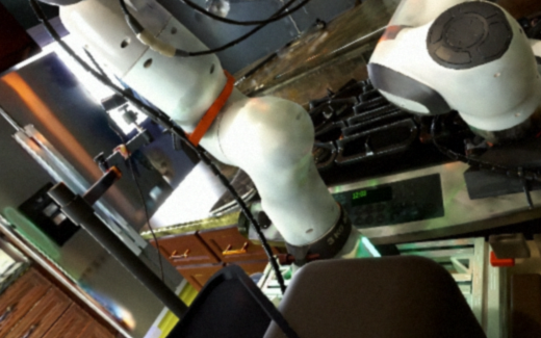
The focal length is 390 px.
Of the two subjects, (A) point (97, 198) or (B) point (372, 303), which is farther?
(A) point (97, 198)

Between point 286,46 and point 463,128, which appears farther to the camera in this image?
point 286,46

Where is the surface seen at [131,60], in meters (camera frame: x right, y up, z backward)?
(-0.169, 0.132, -0.474)

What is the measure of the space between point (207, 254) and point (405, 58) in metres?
1.106

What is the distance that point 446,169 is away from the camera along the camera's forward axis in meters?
0.736

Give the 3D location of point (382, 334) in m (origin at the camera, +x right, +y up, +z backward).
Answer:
(0.109, -0.160, -0.374)

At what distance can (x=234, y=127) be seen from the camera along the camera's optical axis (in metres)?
0.525

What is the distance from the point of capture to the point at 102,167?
874 millimetres

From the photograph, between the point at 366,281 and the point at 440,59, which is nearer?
the point at 440,59

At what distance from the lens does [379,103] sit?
1074mm

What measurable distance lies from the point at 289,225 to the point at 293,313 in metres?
0.174

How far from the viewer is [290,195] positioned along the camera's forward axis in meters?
0.578

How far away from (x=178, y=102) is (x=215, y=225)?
2.363 ft

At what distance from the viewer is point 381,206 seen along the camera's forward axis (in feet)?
2.645

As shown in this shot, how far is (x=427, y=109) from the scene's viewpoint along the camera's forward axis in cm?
43.4

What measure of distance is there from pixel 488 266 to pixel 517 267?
0.153 feet

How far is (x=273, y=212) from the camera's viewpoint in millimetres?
613

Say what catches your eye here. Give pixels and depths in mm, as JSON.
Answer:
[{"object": "grate", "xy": [317, 102], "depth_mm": 1370}]
